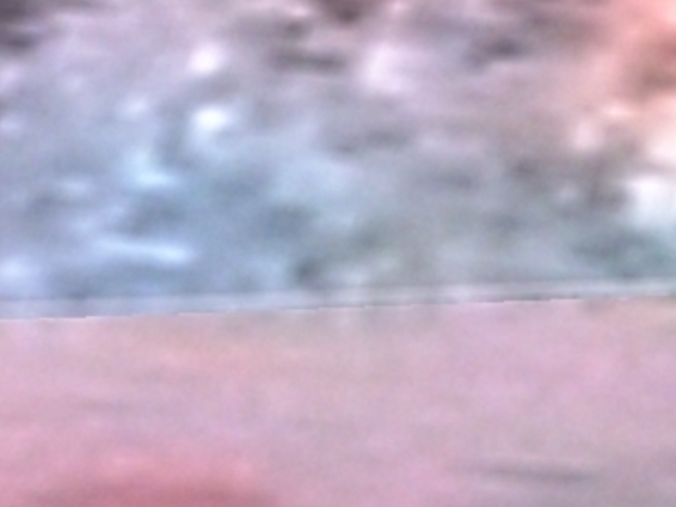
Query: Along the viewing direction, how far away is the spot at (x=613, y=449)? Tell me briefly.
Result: 16.8 centimeters or so.
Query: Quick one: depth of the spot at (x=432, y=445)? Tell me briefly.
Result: Looks like 16.7 centimeters.
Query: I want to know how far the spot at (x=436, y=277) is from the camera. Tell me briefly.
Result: Approximately 15.8 centimeters.
